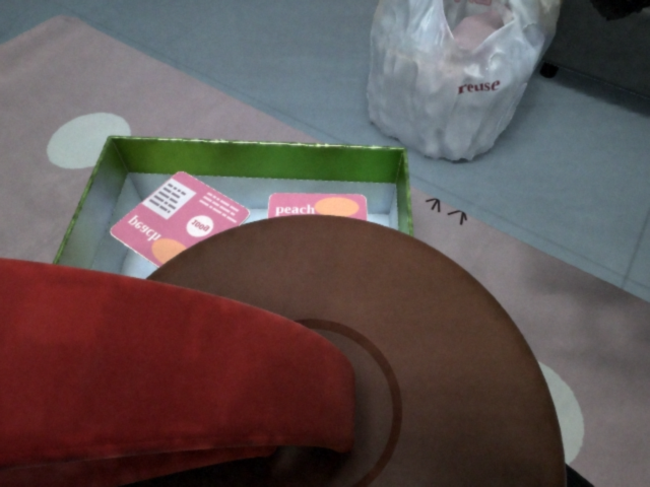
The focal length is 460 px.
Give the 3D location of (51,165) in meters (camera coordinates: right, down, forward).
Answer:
(-0.236, -0.067, 0.397)

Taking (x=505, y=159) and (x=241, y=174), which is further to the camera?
(x=505, y=159)

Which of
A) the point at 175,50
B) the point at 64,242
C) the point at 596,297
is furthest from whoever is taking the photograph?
the point at 175,50

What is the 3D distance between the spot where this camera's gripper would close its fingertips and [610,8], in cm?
20.4

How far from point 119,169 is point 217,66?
95.9 centimetres

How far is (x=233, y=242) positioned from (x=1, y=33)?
157.6 centimetres

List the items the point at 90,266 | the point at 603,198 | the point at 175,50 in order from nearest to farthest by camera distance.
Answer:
the point at 90,266 → the point at 603,198 → the point at 175,50

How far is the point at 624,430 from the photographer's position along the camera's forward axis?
0.922 feet

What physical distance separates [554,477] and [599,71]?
1.234m

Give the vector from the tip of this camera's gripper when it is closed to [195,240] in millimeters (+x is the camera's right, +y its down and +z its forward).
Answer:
(-75, -36, 181)

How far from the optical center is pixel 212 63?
3.913 feet

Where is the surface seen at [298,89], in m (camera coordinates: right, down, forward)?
(-0.067, -0.380, 1.137)

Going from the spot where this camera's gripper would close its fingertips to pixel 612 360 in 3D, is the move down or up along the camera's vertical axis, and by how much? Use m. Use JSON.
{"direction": "down", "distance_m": 0.043}

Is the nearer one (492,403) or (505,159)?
(492,403)

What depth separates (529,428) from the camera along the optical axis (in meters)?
0.055

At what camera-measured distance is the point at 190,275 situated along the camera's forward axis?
6.6cm

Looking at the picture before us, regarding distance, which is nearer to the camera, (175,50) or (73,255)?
(73,255)

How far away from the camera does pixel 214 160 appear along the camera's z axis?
12.85 inches

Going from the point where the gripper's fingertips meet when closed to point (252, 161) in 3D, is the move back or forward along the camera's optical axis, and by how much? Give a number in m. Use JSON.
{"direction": "forward", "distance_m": 0.232}

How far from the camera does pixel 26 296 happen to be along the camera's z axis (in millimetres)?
24

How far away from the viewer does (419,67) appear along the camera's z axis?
858mm

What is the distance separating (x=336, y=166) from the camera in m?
0.326

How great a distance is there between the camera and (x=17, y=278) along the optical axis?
0.024m

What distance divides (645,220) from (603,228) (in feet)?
0.307

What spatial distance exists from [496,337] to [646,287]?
0.957m

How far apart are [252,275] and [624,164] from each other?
116.7 cm

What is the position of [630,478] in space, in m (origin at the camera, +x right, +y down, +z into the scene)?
(0.177, 0.136, 0.267)
